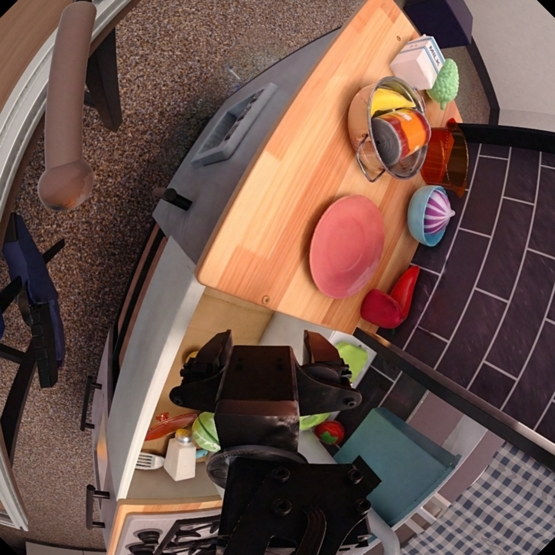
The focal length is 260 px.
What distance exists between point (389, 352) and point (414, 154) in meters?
0.21

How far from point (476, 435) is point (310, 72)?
0.40 m

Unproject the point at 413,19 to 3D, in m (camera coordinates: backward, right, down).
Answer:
(-0.760, 0.723, -1.371)

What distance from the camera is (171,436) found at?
308 millimetres

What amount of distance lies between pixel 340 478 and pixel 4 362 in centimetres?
95.6

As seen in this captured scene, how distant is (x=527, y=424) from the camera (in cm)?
14.0

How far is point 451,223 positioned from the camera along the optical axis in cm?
28.0

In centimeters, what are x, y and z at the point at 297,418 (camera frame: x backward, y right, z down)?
(-7.3, 0.6, 4.4)

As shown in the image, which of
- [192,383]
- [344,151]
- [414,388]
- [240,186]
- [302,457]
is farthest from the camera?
[414,388]

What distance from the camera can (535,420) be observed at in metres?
0.14

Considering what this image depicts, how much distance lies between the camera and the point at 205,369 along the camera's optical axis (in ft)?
0.44

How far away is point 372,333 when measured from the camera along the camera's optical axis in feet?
1.04

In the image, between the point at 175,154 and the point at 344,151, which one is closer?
the point at 344,151

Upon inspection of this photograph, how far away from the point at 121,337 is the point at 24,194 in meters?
0.44

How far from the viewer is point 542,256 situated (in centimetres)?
17.7

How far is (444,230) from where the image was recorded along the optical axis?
283 mm

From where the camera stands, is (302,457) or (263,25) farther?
(263,25)

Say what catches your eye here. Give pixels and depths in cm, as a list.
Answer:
- pink plate [346, 232]: 23.0 cm
